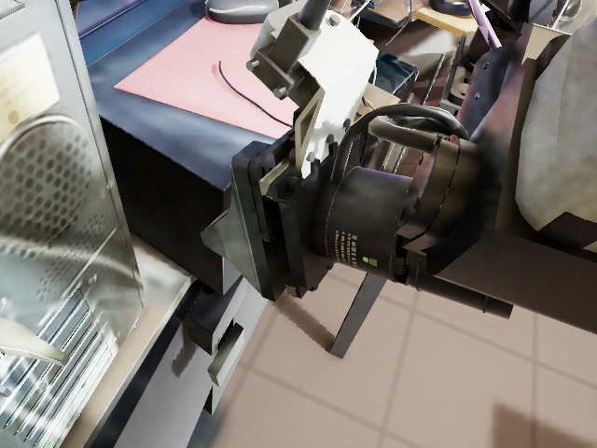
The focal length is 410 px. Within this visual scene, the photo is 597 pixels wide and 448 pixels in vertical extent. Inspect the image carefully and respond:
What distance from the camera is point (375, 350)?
1.247m

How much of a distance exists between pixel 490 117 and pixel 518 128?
1.18 inches

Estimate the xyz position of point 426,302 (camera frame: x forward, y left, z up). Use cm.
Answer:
(138.2, -42.8, -26.3)

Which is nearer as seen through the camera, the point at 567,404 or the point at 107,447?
the point at 107,447

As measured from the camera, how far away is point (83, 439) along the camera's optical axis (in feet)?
1.228

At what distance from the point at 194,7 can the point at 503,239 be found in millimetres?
573

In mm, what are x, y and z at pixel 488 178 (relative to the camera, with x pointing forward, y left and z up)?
(114, -52, 12)

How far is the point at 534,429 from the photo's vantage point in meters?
1.161

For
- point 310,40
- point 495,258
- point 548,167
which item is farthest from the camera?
point 310,40

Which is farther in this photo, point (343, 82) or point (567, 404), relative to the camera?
point (567, 404)

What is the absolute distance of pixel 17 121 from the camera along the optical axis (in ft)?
0.674

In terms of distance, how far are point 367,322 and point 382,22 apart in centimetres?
86.2

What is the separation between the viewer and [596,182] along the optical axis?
0.078 metres

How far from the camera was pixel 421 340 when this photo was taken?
129.0 centimetres

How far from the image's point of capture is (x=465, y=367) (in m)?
1.253

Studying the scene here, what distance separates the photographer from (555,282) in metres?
0.109

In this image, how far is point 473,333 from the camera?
4.368ft

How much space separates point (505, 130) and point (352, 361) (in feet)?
3.885

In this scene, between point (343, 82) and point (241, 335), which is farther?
point (241, 335)

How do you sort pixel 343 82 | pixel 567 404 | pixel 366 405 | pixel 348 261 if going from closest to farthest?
pixel 343 82
pixel 348 261
pixel 366 405
pixel 567 404

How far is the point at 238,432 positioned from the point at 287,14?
1.072m

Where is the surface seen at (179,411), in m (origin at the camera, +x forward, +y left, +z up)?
(0.661, 0.190, -0.299)

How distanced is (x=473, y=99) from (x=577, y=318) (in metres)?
0.126
